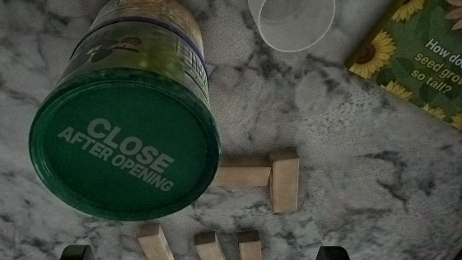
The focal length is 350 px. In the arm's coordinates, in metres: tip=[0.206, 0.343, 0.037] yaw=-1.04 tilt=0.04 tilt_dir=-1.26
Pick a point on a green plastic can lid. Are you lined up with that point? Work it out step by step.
Green plastic can lid: pixel (100, 150)
Going straight down, the gripper lands at: (198, 135)
Offset right in the image ≈ -0.046 m
Offset up in the image ≈ -0.007 m
Image right, in the arm's axes = (cos(yaw), sin(yaw)) = (cos(-1.04), sin(-1.04)) = (0.506, -0.862)
Image up, in the arm's axes = (-sin(yaw), cos(yaw)) = (0.862, 0.506)
Move = offset right × image right + offset up × image up = -0.046 × (0.506, -0.862) + (-0.007) × (0.862, 0.506) = (-0.029, 0.036) m
Goal = tip + move = (0.206, 0.343) + (-0.029, 0.036) = (0.177, 0.379) m
Distance to move = √((-0.029)² + 0.036²) = 0.046 m
Lined up (within 0.02 m)? 0.046 ≥ 0.02, so no
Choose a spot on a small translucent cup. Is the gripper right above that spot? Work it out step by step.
Small translucent cup: pixel (277, 23)
Going straight down, the gripper lands at: (198, 135)
Offset right in the image ≈ 0.062 m
Offset up in the image ≈ 0.005 m
Image right, in the arm's axes = (cos(yaw), sin(yaw)) = (cos(-1.04), sin(-1.04)) = (0.506, -0.862)
Image up, in the arm's axes = (-sin(yaw), cos(yaw)) = (0.862, 0.506)
Move = offset right × image right + offset up × image up = 0.062 × (0.506, -0.862) + 0.005 × (0.862, 0.506) = (0.036, -0.051) m
Goal = tip + move = (0.206, 0.343) + (0.036, -0.051) = (0.242, 0.292) m
Distance to move = √(0.036² + (-0.051)²) = 0.062 m
Lined up (within 0.02 m)? 0.062 ≥ 0.02, so no
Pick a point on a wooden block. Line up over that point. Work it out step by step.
Wooden block: pixel (245, 242)
Going straight down, the gripper lands at: (198, 135)
Offset right in the image ≈ 0.058 m
Offset up in the image ≈ -0.244 m
Image right, in the arm's axes = (cos(yaw), sin(yaw)) = (cos(-1.04), sin(-1.04)) = (0.506, -0.862)
Image up, in the arm's axes = (-sin(yaw), cos(yaw)) = (0.862, 0.506)
Move = offset right × image right + offset up × image up = 0.058 × (0.506, -0.862) + (-0.244) × (0.862, 0.506) = (-0.181, -0.173) m
Goal = tip + move = (0.206, 0.343) + (-0.181, -0.173) = (0.025, 0.170) m
Distance to move = √((-0.181)² + (-0.173)²) = 0.250 m
Lined up before moving (within 0.02 m)? 0.250 ≥ 0.02, so no
